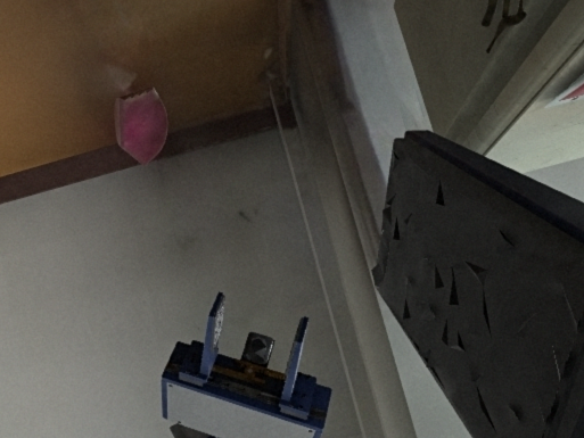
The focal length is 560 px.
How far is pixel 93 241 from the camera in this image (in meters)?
1.388

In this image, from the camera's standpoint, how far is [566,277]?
49mm

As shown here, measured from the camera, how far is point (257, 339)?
0.521 meters

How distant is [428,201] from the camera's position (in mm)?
77

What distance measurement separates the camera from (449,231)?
70mm

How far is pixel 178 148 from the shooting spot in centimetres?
143.8

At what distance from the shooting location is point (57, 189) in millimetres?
1421

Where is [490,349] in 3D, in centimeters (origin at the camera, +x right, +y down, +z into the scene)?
(2.0, 1.4, 6.0)

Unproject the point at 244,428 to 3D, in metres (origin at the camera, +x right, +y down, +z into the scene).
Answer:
(-0.050, 0.204, 0.517)

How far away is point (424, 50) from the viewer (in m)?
0.613

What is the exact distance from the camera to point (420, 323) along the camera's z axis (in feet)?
0.254

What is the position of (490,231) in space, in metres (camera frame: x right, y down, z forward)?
(0.019, 0.002, 0.061)
